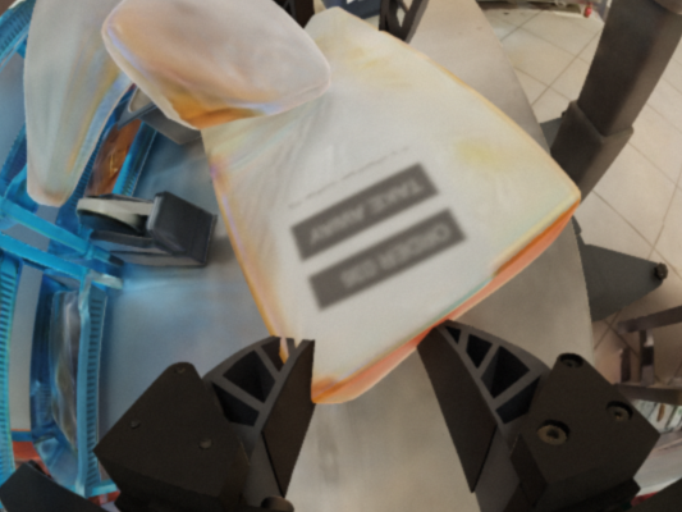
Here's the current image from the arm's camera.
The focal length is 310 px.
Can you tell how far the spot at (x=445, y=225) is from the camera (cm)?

9.1 centimeters

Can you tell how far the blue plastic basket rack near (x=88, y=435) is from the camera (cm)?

25.2 centimeters

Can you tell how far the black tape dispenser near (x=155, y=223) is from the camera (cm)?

24.4 centimeters

